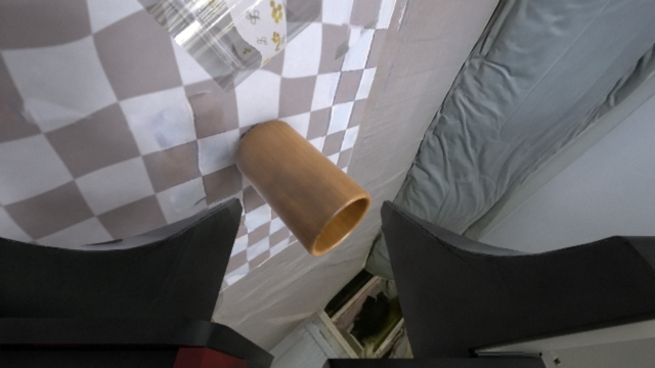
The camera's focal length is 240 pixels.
How far into the scene is the tan bamboo cup seen at (x=309, y=213), counting from the camera? No need to be exact.
Answer: 18 cm
How far into the scene is the point at (x=213, y=215), counting from the camera? No need to be exact.
Answer: 11 cm
How far into the scene is the point at (x=588, y=35), counting from the camera? No need to be exact.
Answer: 58 cm
How far into the scene is the point at (x=578, y=3), counting from the camera? No need to be exact.
Answer: 53 cm
How far into the scene is the point at (x=203, y=294), counting from the camera? No need to be exact.
Answer: 11 cm
How far into the scene is the point at (x=491, y=135), counting from the camera? No need to be exact.
Answer: 80 cm
Of the point at (x=117, y=322) and the point at (x=297, y=166), which has the smaller depth?
Answer: the point at (x=117, y=322)
Please determine how far apart the tan bamboo cup seen at (x=309, y=213) and the point at (x=491, y=135) are. No need to be exact.
Answer: 85 cm
